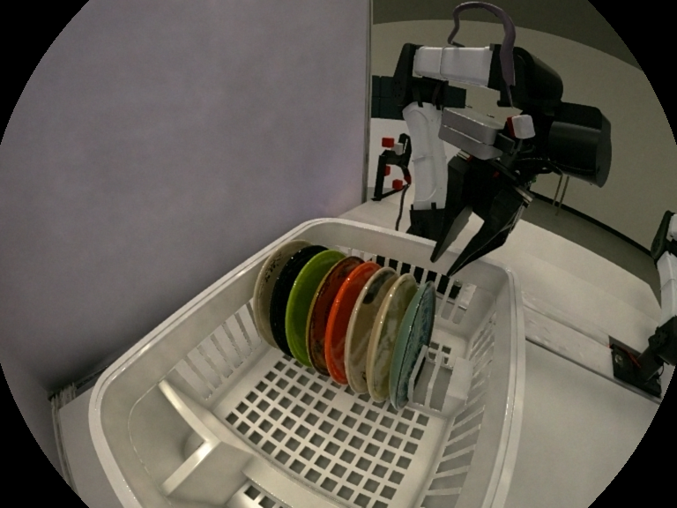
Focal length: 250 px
Give me the direct distance from the grey blue plate @ (422, 317) to the white dish rack @ (140, 394). A rough figure will do.
Answer:
34 cm
Next, the distance between point (197, 307) and point (358, 262). A rough figure will do.
Answer:
About 19 cm, straight-line.
Compared with point (530, 197), is point (197, 307) closer to the camera?
Answer:
No.
Along the viewing direction, how far away is point (504, 149)? A rough figure will do.
Answer:
I'd estimate 12 cm.
What's the z-distance of the grey blue plate @ (422, 317) from the camera? A rough figure will do.
Answer:
30 cm or so.
